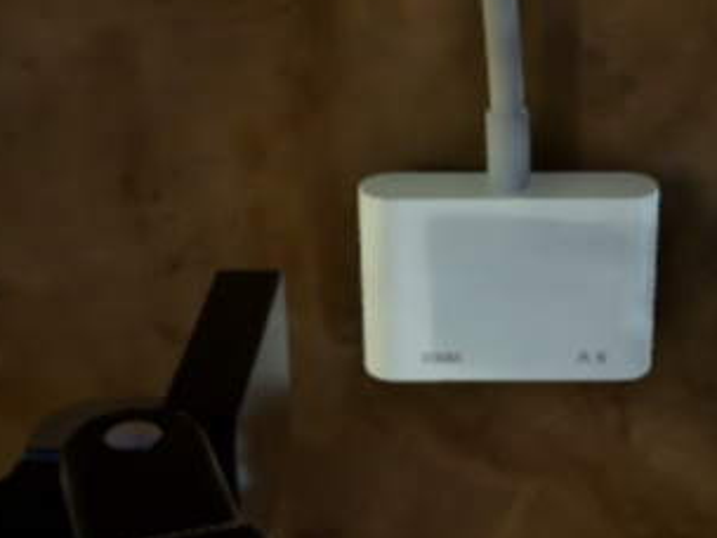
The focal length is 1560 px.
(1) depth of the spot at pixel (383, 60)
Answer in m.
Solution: 0.200 m or so.
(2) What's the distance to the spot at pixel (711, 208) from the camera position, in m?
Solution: Roughly 0.202 m from the viewpoint.
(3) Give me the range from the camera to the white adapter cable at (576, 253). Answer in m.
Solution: About 0.195 m.
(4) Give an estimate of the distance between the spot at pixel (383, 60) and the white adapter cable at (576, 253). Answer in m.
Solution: Roughly 0.035 m in a straight line.
